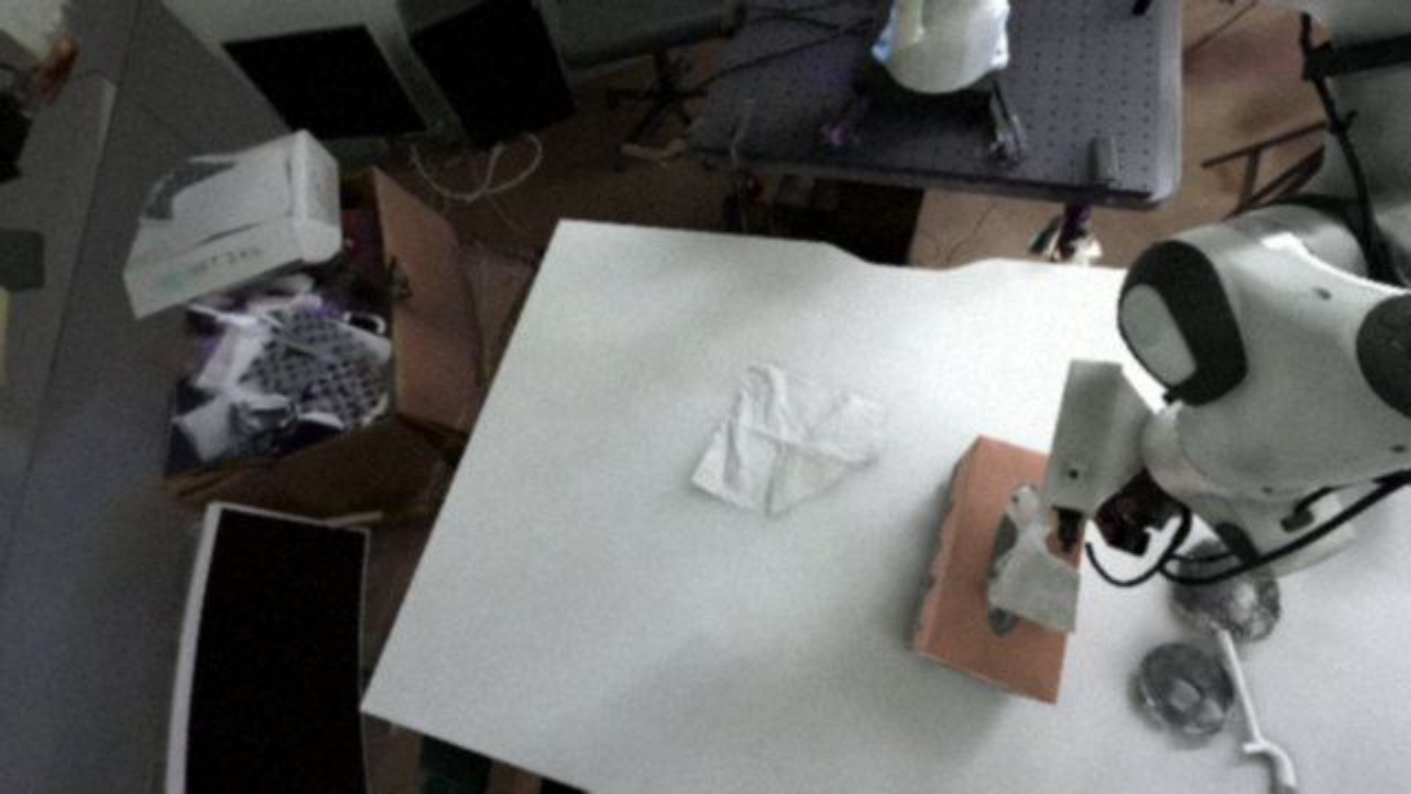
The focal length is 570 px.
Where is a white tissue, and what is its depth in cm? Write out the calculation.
Location: (761, 444)
Endpoints: (765, 515), (820, 384)
Apparent span = √((820 − 765)² + (515 − 384)²) = 142 px
Physical span ≈ 20.2 cm
Depth = focal length × physical span / apparent span = 570 × 20.2 / 142 = 81.1 cm
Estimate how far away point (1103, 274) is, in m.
0.801
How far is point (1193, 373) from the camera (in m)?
0.353
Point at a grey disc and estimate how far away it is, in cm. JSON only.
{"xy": [1200, 693], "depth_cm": 58.8}
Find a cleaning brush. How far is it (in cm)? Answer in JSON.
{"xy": [1248, 598], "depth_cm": 58.1}
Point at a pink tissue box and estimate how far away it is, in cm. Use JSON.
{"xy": [1035, 667], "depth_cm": 52.7}
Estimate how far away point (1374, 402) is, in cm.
27.7
